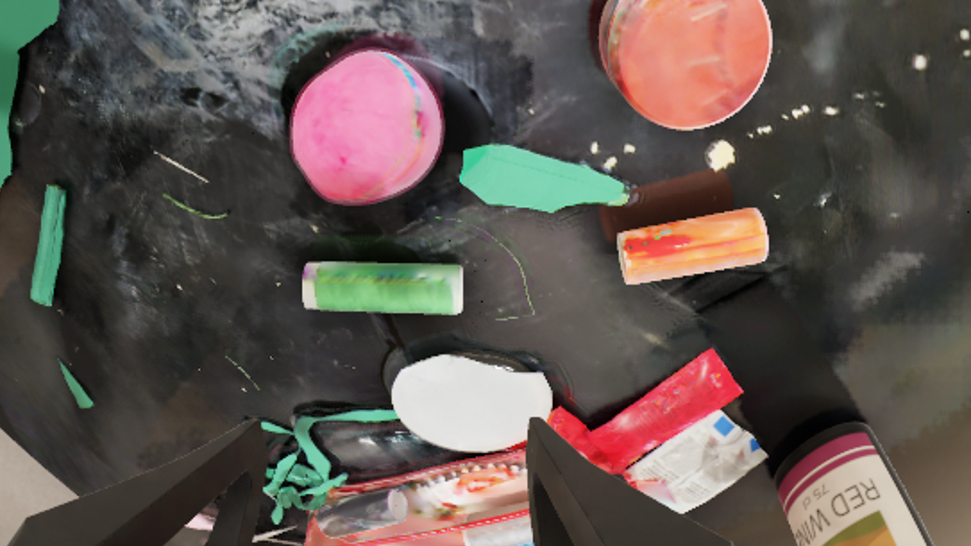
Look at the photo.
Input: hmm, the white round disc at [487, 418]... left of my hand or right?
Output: The white round disc is positioned to the gripper's right.
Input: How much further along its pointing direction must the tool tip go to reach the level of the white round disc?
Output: Only counting the approach direction, the white round disc is forward of the fingertip plane by 82mm.
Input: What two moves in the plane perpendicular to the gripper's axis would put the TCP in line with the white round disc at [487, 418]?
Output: The alignment correction needed for the white round disc at [487, 418] in the tool frame is 31mm to the right and 57mm down.
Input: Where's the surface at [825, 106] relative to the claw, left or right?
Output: Aligning the TCP with the surface at [825, 106] requires a shift to the right.
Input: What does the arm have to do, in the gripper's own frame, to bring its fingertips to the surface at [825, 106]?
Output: The fingertips will meet the surface at [825, 106] after a gripper-frame move of 149mm to the right, 84mm up and 64mm forward.
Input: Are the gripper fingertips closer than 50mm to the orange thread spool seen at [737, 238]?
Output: No.
